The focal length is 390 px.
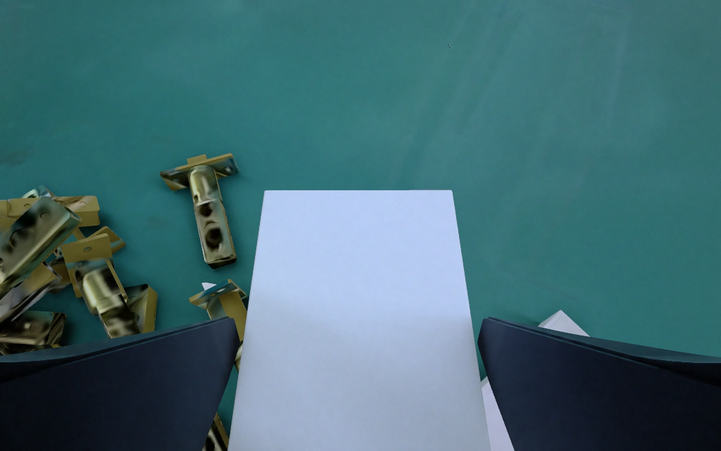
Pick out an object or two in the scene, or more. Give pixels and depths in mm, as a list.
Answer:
- brass door latch (35,249): 215 mm

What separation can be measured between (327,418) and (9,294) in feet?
0.766

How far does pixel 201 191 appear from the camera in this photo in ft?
0.983

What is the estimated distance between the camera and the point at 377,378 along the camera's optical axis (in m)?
0.112

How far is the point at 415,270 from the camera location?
0.129 metres

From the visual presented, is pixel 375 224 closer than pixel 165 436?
No

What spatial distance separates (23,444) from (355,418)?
0.077 metres

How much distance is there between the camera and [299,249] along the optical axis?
5.22 inches

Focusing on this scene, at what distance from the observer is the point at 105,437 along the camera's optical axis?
0.200 ft

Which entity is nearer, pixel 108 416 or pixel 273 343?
pixel 108 416

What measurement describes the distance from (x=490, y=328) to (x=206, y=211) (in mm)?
246

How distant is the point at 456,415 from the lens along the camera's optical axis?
0.107 m

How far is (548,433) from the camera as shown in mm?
79

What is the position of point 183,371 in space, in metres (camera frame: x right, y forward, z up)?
(-0.039, 0.085, -0.032)

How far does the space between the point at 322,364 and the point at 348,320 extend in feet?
0.049

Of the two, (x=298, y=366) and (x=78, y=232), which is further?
(x=78, y=232)

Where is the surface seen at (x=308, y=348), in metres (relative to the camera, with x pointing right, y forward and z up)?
(-0.015, 0.116, -0.037)

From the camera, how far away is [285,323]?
12.0cm
